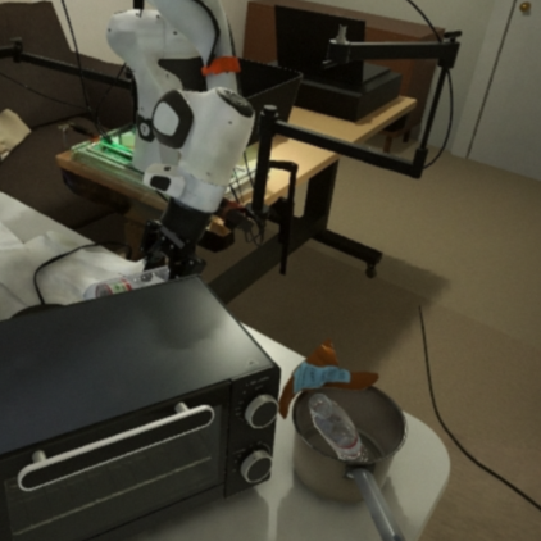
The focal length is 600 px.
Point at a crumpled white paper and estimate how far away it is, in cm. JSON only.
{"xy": [9, 271], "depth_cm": 116.5}
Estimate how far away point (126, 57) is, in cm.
140.0
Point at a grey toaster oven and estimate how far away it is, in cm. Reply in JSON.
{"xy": [174, 418], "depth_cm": 62.8}
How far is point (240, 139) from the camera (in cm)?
90.6
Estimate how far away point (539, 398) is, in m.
2.051
